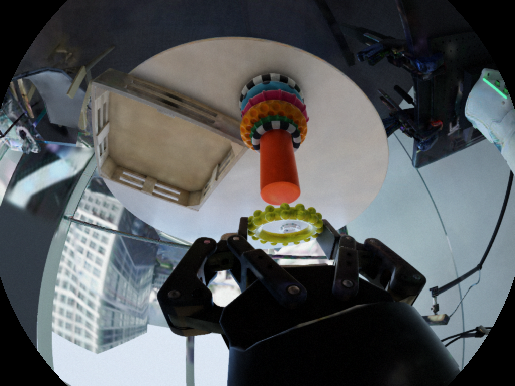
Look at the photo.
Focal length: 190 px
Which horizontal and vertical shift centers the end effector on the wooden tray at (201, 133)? Just 12.6 cm to the left and 9.3 cm up.
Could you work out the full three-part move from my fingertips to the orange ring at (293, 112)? The orange ring at (293, 112) is 2.1 cm to the right, 11.1 cm up and 6.4 cm forward.
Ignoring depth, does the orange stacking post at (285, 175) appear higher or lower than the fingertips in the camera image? The orange stacking post at (285, 175) is higher in the camera image.
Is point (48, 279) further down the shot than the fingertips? Yes.
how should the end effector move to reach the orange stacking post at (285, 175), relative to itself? The move is 0.2 cm to the right, 4.5 cm up and 0.9 cm forward.
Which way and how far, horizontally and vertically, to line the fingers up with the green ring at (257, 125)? I'd say 2.2 cm to the left and 9.4 cm up.
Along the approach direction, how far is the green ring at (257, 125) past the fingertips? That'd be 6.7 cm.
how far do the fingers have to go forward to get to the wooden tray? The wooden tray: 20.7 cm.
